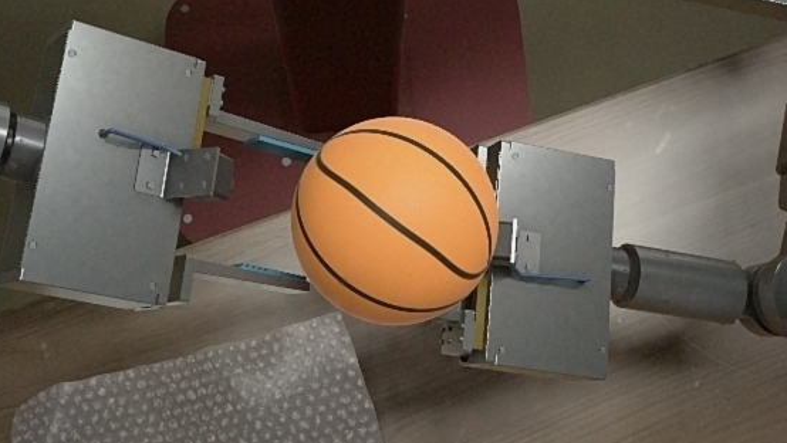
Operator: What width must the gripper clear to close on the orange ball (metres)?
Robot: ~0.116 m.
Operator: Give me the depth of the orange ball. Give it in metres.
Robot: ~0.558 m.
